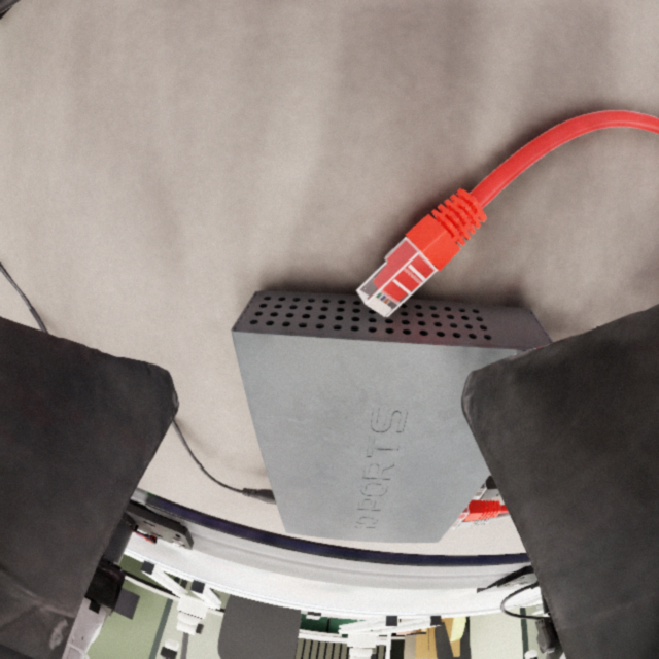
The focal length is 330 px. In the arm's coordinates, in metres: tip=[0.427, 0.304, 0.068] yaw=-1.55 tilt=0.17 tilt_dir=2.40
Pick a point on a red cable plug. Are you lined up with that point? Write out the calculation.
Red cable plug: at (396, 273)
Where the gripper would land: (332, 283)
Error right in the image ≈ 0.019 m
Error up in the image ≈ 0.013 m
Image right, in the arm's axes = (cos(yaw), sin(yaw)) = (cos(-1.55), sin(-1.55)) = (0.021, -1.000)
Image up, in the arm's axes = (-sin(yaw), cos(yaw)) = (1.000, 0.021)
Move = error right × image right + error up × image up = 0.019 × (0.021, -1.000) + 0.013 × (1.000, 0.021) = (0.013, -0.019) m
Target = tip + move = (0.427, 0.304) + (0.013, -0.019) = (0.440, 0.285) m
Length of the move = √(0.013² + (-0.019)²) = 0.023 m
Lined up (within 0.02 m)? 0.023 ≥ 0.02, so no
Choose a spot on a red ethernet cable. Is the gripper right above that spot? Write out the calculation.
Red ethernet cable: at (547, 141)
Where the gripper would land: (332, 283)
Error right in the image ≈ 0.061 m
Error up in the image ≈ 0.055 m
Image right, in the arm's axes = (cos(yaw), sin(yaw)) = (cos(-1.55), sin(-1.55)) = (0.021, -1.000)
Image up, in the arm's axes = (-sin(yaw), cos(yaw)) = (1.000, 0.021)
Move = error right × image right + error up × image up = 0.061 × (0.021, -1.000) + 0.055 × (1.000, 0.021) = (0.056, -0.060) m
Target = tip + move = (0.427, 0.304) + (0.056, -0.060) = (0.483, 0.244) m
Length of the move = √(0.056² + (-0.060)²) = 0.082 m
Lined up (within 0.02 m)? 0.082 ≥ 0.02, so no
